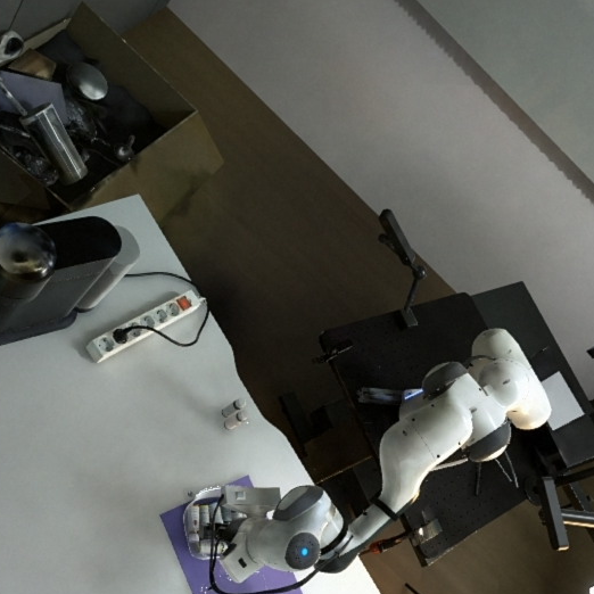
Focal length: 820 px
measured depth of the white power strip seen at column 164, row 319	6.6 ft
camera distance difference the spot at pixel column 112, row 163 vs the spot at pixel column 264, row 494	3.1 ft
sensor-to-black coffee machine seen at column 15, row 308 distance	5.4 ft
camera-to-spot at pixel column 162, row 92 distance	9.2 ft
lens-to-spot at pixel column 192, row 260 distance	10.4 ft
